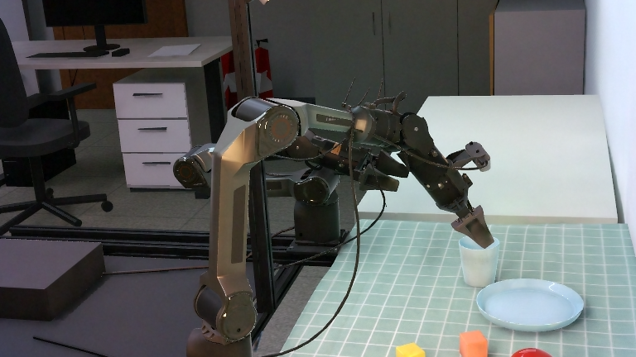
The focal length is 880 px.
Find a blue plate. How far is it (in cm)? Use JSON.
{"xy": [533, 299], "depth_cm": 156.8}
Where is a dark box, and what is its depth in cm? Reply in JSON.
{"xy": [60, 268], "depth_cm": 173.6}
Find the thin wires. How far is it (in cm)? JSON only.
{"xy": [89, 351], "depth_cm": 153.9}
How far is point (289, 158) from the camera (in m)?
1.755
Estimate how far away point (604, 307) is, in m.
1.538
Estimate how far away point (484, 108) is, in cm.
295.6
